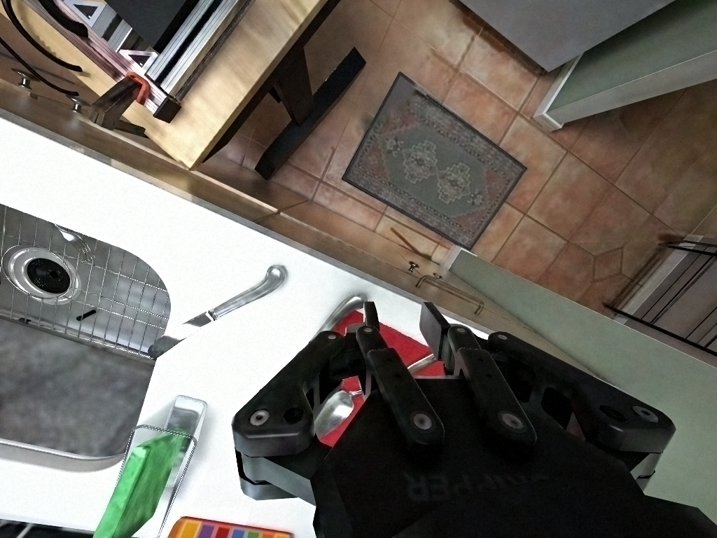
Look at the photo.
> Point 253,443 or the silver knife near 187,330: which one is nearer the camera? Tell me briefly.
Point 253,443 is in front.
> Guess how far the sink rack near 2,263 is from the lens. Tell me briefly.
It's about 468 mm away.
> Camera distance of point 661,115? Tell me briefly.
Depth: 1181 mm.
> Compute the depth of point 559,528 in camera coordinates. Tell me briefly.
Roughly 30 mm from the viewpoint.
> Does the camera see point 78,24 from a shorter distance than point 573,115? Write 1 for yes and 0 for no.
1
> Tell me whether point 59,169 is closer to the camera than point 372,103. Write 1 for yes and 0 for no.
1
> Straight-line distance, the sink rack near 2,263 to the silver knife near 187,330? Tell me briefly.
About 514 mm.
